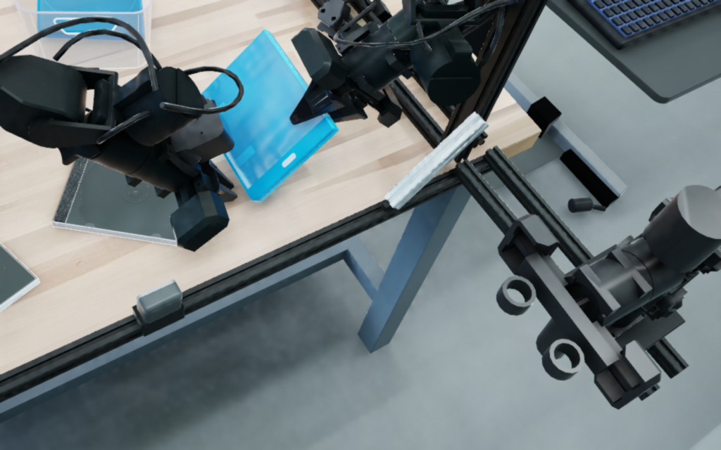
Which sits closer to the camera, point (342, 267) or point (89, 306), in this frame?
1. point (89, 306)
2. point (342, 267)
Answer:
1
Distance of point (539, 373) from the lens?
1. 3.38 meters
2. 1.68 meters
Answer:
2
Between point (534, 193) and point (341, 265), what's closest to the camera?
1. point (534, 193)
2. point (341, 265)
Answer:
1
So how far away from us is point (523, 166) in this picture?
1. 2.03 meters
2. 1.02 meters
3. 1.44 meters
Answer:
1
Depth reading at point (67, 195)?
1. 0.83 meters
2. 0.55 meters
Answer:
1
